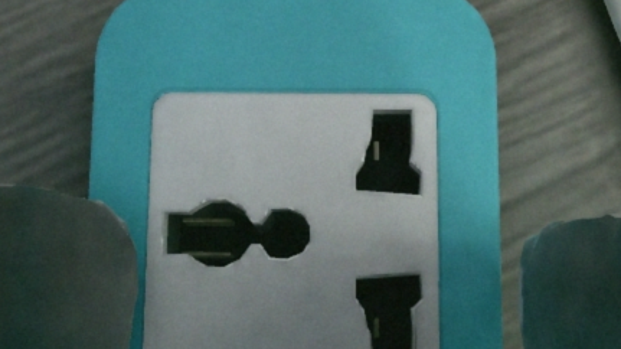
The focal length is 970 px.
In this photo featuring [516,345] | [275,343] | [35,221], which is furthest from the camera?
[516,345]

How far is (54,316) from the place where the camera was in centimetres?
7.6

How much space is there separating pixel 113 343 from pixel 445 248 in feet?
0.133

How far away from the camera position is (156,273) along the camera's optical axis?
0.372 ft

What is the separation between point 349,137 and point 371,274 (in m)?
0.016

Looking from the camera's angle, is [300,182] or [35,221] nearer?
[35,221]

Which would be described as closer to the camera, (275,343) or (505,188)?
(275,343)

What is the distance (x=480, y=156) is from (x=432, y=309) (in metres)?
0.019

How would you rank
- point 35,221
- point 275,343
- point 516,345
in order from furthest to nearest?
point 516,345
point 275,343
point 35,221

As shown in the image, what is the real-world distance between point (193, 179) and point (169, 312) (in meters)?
0.016

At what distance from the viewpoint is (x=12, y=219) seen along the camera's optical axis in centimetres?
6.6

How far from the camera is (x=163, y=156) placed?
0.380 ft

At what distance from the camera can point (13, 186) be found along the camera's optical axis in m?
0.066

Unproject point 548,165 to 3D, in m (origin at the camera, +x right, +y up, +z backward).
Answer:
(0.036, 0.001, -0.146)

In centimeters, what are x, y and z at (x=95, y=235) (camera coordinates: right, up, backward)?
(-1.9, -0.5, -8.7)

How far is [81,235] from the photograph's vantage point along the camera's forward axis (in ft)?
0.270

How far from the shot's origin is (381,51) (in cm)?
11.7

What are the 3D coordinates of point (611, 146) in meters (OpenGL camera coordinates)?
(0.046, 0.004, -0.146)

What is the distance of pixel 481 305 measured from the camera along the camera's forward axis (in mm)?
112

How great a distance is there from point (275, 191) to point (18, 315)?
5.0 centimetres

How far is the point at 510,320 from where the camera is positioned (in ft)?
0.467

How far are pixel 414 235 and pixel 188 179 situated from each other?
0.027 meters

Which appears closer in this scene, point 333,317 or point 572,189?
point 333,317
